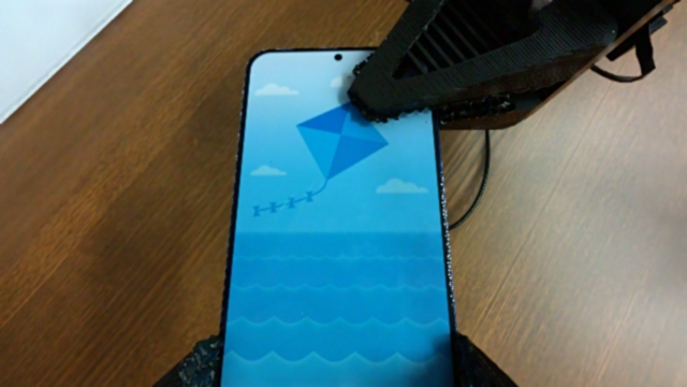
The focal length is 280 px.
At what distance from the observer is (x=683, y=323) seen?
245 mm

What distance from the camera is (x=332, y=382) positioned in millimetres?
84

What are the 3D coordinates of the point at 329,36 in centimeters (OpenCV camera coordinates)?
(-1.6, -17.2, 30.5)

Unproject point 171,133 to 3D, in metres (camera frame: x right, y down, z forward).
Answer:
(-0.170, -0.059, 0.277)

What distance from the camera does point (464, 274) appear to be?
25.1 cm

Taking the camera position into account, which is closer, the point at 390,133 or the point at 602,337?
the point at 390,133

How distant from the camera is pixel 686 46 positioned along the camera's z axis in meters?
0.310

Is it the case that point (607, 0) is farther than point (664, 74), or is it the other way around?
point (664, 74)

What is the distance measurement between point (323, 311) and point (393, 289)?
2.3 centimetres

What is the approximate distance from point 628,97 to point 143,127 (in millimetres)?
501

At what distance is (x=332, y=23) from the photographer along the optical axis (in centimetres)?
30.9

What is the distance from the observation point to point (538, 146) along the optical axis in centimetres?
28.0

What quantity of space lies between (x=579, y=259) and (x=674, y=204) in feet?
0.378

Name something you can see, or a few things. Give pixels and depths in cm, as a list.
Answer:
- black charging cable (480, 194): 25.5 cm

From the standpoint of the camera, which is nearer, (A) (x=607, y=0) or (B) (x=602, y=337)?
(A) (x=607, y=0)

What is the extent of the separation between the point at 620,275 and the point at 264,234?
32.5 cm

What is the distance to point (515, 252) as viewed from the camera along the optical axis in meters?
0.256

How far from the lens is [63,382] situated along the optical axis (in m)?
0.227
